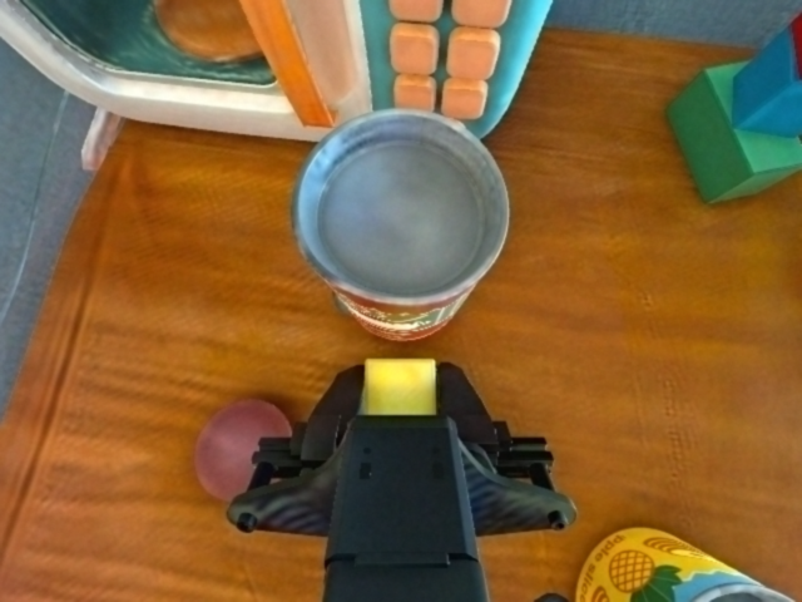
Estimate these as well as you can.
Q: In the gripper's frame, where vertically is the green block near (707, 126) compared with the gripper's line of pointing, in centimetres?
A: Nudge it 10.2 cm up.
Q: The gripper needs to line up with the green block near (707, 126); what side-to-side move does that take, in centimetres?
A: For the green block near (707, 126): 15.6 cm to the right.
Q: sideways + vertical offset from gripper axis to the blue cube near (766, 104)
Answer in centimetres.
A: To center the blue cube near (766, 104) on the tool axis, the gripper moves 15.9 cm to the right and 11.1 cm up.
